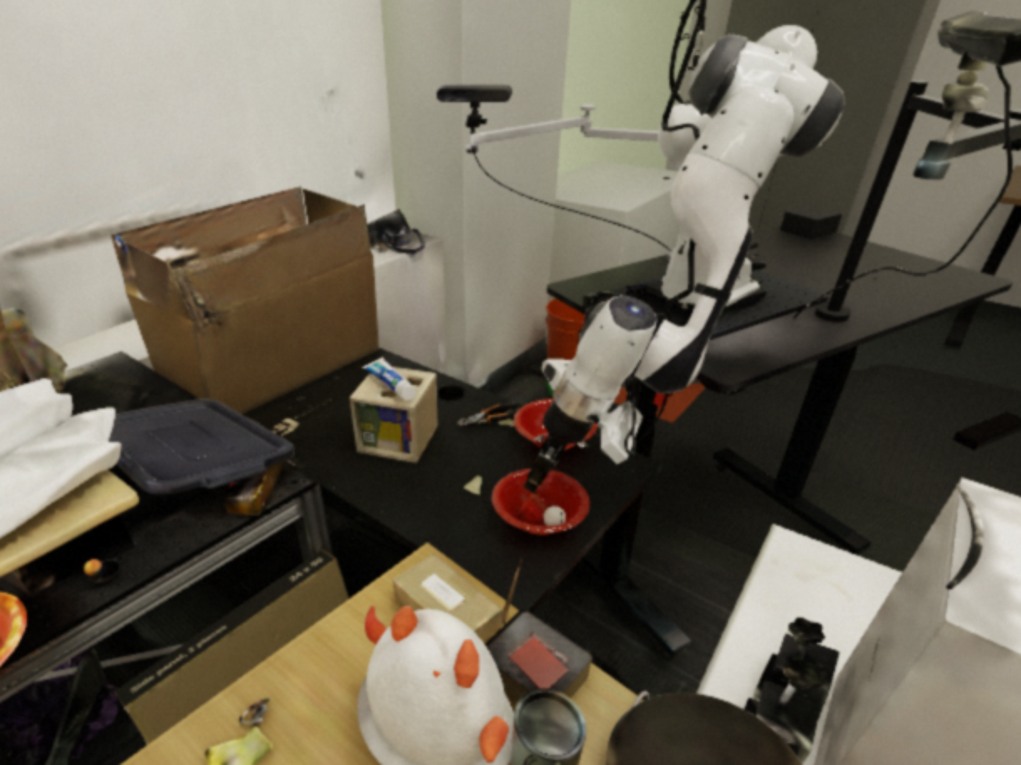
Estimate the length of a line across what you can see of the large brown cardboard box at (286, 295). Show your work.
Actual span ≈ 57.1 cm
Edge pixels: (140, 333), (374, 273)
Span in the image = √((374 − 140)² + (333 − 273)²) = 242 px
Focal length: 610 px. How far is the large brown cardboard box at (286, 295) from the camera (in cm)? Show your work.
Depth = focal length × actual span ÷ span in the image = 610 × 57.1 ÷ 242 = 143.9 cm
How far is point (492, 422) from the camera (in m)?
1.390
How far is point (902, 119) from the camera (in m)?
1.111
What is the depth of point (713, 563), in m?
2.008
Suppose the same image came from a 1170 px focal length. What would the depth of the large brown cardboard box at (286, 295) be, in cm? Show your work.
Depth = focal length × actual span ÷ span in the image = 1170 × 57.1 ÷ 242 = 276.1 cm
